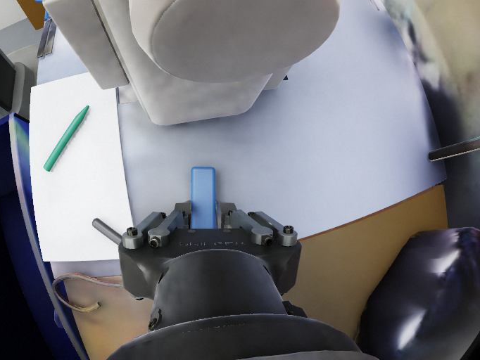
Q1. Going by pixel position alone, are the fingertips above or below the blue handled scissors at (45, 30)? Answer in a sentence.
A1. In the 2D image, the fingertips are below the blue handled scissors at (45, 30).

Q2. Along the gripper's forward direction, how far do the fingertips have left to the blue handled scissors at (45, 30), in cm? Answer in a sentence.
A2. The blue handled scissors at (45, 30) lie ahead of the gripper tips, along the gripper axis, by 5.9cm.

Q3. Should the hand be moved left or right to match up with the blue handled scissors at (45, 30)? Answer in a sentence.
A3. From the hand's current position, the blue handled scissors at (45, 30) are to the left.

